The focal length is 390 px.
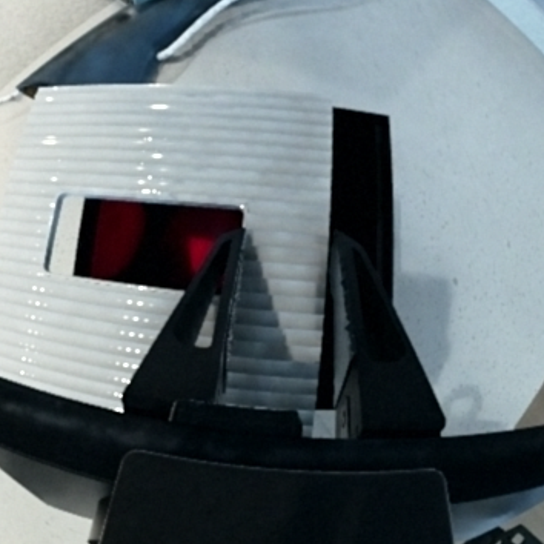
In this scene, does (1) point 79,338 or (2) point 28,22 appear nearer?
(1) point 79,338

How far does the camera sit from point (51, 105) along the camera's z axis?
12.9 centimetres

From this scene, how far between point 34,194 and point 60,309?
45 millimetres

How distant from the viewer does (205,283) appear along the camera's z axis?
101 mm

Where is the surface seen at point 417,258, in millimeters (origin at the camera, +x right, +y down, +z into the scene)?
(124, -9, 317)

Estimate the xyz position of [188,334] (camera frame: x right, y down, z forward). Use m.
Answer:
(-0.021, 0.016, 0.094)

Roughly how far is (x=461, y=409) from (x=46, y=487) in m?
0.339

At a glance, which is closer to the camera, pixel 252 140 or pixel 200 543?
pixel 200 543

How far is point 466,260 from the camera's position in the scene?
32.3 centimetres

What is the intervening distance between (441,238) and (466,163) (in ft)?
0.275

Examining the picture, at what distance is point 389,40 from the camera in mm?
340

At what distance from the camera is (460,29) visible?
35.5cm

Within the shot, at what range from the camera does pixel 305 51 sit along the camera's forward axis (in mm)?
327

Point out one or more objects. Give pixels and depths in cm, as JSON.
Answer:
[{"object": "white cable", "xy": [188, 33], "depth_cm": 29.4}]

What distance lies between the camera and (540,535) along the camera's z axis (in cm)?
113.3

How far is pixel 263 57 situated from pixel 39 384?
0.326 meters

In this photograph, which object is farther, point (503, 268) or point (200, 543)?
point (503, 268)

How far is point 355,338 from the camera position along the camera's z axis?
81 millimetres
